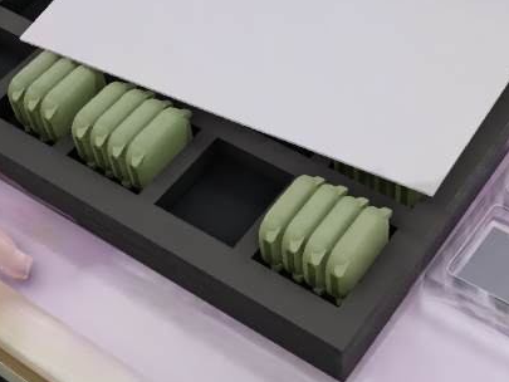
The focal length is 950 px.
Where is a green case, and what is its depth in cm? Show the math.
Position in the image: (156, 155)
Edges: (129, 173), (190, 111)
Size in pixels = sqrt((190 - 129)^2 + (173 - 111)^2) = 87 px
Real size ≈ 5.3 cm
Depth = focal length * real size / size in pixels = 950 * 5.3 / 87 = 57.9 cm
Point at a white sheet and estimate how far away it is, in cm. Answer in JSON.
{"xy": [356, 53], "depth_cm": 58.9}
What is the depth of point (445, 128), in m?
0.546
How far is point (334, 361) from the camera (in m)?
0.504
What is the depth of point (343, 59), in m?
0.586
